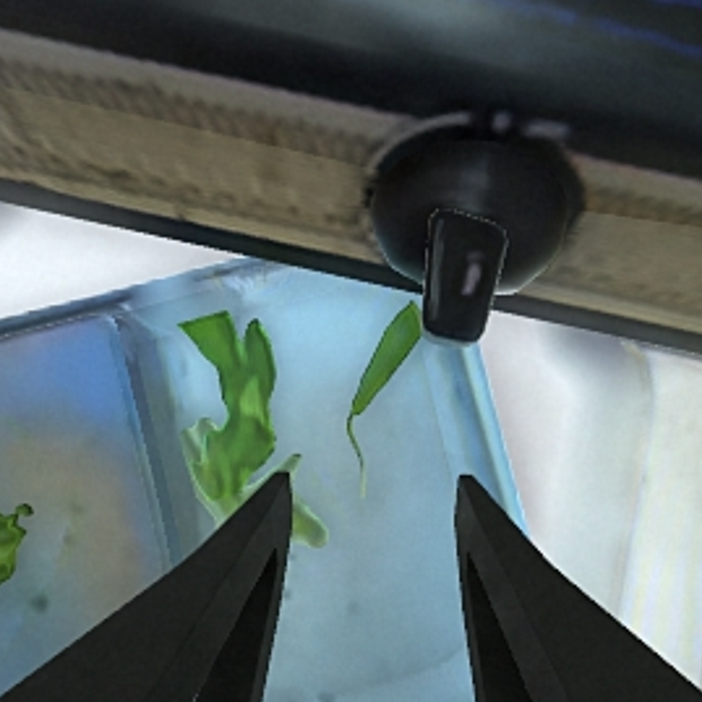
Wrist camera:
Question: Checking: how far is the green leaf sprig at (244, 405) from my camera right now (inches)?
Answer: Around 7.5 inches.

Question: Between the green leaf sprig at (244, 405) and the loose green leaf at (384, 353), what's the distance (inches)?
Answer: Around 2.3 inches.

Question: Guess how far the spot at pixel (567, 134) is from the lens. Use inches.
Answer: Around 3.5 inches.

